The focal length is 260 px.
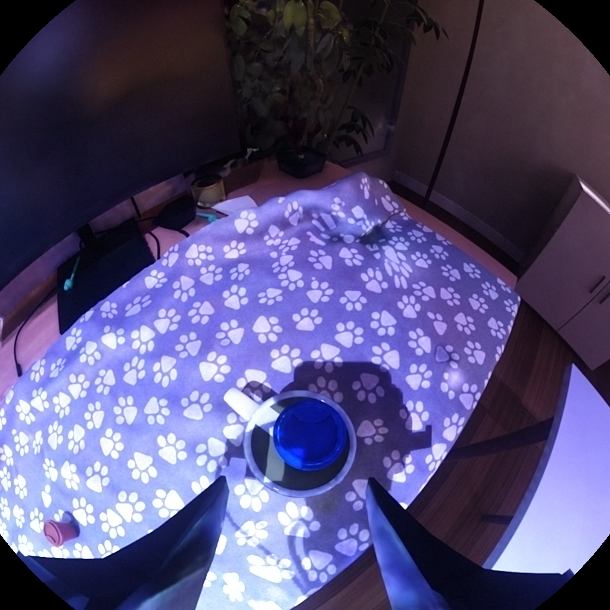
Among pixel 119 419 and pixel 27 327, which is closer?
pixel 119 419

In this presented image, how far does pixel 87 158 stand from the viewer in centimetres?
21.5

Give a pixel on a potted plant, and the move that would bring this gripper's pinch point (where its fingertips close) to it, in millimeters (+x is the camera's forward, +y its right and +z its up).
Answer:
(302,160), offset (430, -2, 390)

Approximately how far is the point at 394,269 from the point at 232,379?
0.879ft

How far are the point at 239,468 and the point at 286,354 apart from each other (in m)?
0.134

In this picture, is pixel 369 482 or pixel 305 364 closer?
pixel 369 482

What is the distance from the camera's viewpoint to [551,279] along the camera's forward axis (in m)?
1.045

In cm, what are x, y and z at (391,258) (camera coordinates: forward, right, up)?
(38.2, 13.2, 7.0)

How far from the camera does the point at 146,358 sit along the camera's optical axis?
273mm

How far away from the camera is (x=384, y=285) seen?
35.1 centimetres

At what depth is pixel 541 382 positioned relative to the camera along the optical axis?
0.999 m

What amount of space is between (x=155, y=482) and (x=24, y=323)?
0.402 m

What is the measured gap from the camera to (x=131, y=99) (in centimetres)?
20.6

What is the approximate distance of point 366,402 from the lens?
10.18 inches

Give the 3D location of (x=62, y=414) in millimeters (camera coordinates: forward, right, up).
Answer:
(216, -316, -143)

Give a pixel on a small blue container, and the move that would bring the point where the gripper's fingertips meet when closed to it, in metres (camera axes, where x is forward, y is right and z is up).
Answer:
(295, 430), offset (0.035, -0.001, 0.010)

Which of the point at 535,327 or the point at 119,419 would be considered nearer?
the point at 119,419

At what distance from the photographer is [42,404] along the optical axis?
209 mm

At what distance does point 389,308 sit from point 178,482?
12.57 inches
